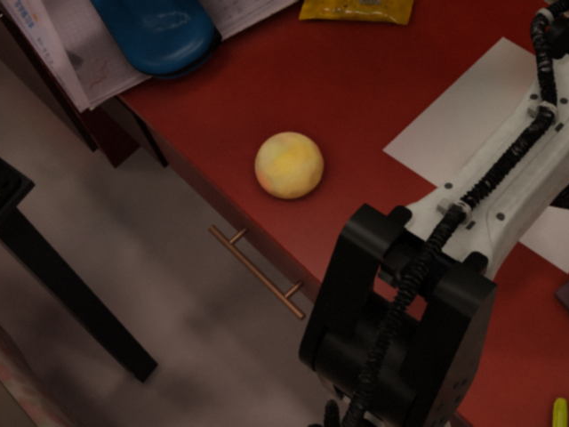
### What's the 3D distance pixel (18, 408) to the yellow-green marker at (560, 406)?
763 mm

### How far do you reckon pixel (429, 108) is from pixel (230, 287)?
It comes to 874 mm.

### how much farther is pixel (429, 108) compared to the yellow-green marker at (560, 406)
Around 173 mm, I think.

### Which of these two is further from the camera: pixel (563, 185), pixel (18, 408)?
It's pixel (18, 408).

